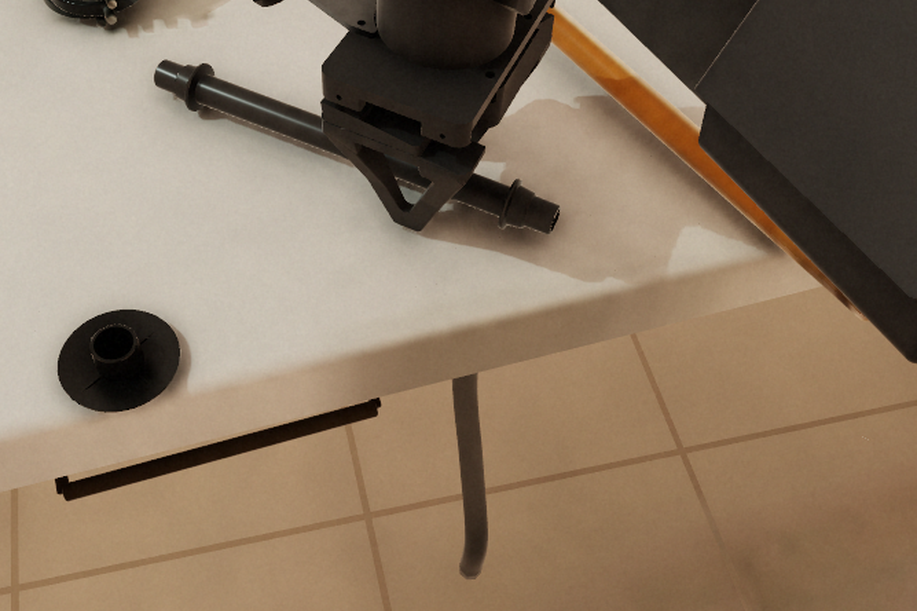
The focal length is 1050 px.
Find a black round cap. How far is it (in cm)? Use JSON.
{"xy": [103, 365], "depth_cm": 43.1}
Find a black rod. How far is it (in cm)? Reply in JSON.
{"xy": [250, 102], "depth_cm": 51.9}
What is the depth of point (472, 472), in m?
1.022
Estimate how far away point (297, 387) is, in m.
0.467
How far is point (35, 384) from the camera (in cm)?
44.0
